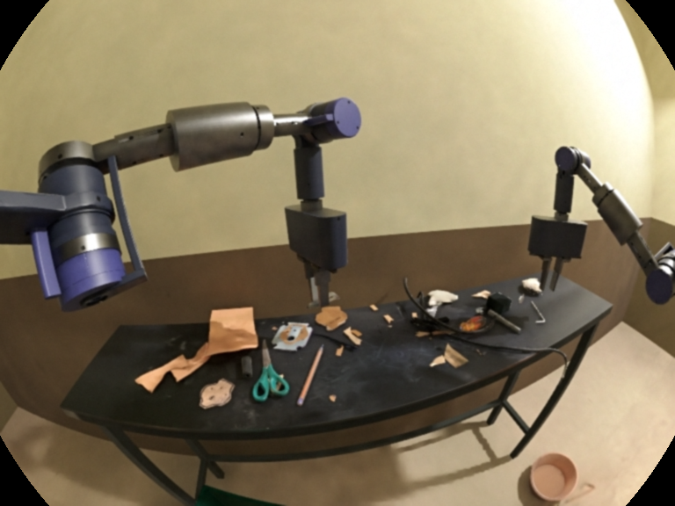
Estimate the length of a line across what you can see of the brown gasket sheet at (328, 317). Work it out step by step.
Physical size ≈ 7.4 cm
Edges: (316, 317), (347, 317)
Size in the image = 347 − 316 = 31 px
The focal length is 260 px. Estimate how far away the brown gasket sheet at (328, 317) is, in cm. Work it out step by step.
Distance = focal length × physical size ÷ size in the image = 260 × 7.4 ÷ 31 = 62.1 cm
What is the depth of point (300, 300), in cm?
72.7
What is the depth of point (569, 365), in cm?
60.9
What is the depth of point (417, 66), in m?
0.566
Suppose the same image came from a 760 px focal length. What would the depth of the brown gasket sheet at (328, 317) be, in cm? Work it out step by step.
Distance = focal length × physical size ÷ size in the image = 760 × 7.4 ÷ 31 = 181.4 cm
